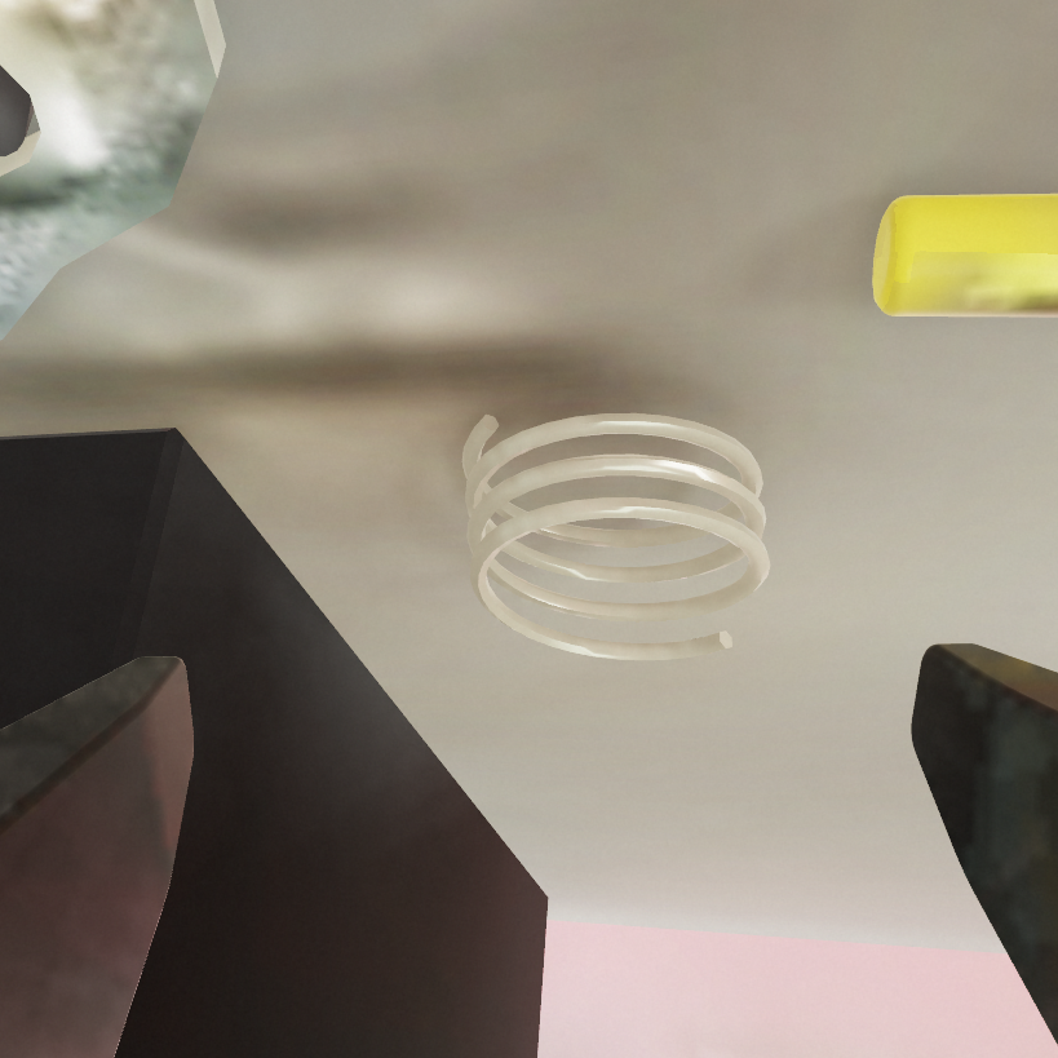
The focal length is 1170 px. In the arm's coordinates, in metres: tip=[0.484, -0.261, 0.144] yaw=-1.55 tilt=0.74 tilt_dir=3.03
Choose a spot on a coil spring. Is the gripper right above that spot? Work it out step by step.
Coil spring: pixel (743, 492)
Where the gripper would land: (583, 242)
Gap right in the picture ≈ 0.024 m
Gap up in the picture ≈ -0.028 m
Picture right, in the arm's axes = (cos(yaw), sin(yaw)) = (cos(-1.55), sin(-1.55)) = (0.021, -1.000)
Picture up, in the arm's axes = (-sin(yaw), cos(yaw)) = (1.000, 0.021)
Move = gap right × picture right + gap up × picture up = 0.024 × (0.021, -1.000) + (-0.028) × (1.000, 0.021) = (-0.027, -0.025) m
Target = tip + move = (0.484, -0.261) + (-0.027, -0.025) = (0.457, -0.286) m
Length of the move = √((-0.027)² + (-0.025)²) = 0.037 m
Lined up (within 0.02 m)? 0.037 ≥ 0.02, so no
